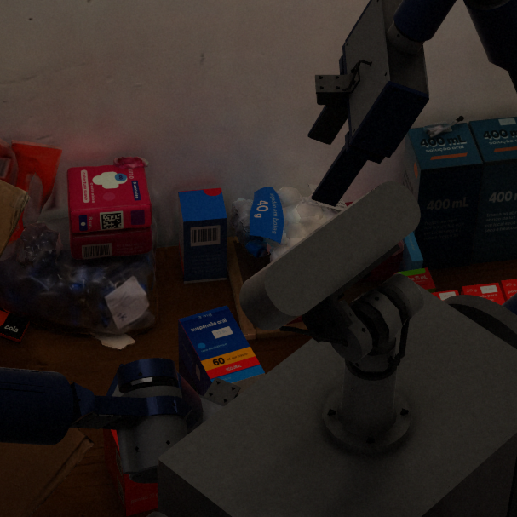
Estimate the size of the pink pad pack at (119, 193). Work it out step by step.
Real span: about 9.1 cm
Opposite edges: (67, 197), (148, 191)
Span in the image = sqrt((148 - 67)^2 + (197 - 191)^2) = 81 px
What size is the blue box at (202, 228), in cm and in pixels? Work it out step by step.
Real span: about 11.3 cm
Opposite edges: (202, 189), (204, 281)
Span in the image = sqrt((204 - 202)^2 + (281 - 189)^2) = 92 px
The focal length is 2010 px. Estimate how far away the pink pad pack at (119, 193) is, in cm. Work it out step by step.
Distance from the camera = focal length * real span / span in the image = 2010 * 9.1 / 81 = 225.8 cm
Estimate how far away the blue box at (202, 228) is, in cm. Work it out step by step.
Distance from the camera = focal length * real span / span in the image = 2010 * 11.3 / 92 = 246.9 cm
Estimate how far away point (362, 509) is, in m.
1.485
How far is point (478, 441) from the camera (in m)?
1.534
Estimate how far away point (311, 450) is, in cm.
152.5
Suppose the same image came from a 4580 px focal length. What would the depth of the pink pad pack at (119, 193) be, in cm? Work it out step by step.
Distance from the camera = focal length * real span / span in the image = 4580 * 9.1 / 81 = 514.5 cm
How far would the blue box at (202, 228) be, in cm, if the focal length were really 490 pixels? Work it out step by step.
Distance from the camera = focal length * real span / span in the image = 490 * 11.3 / 92 = 60.2 cm
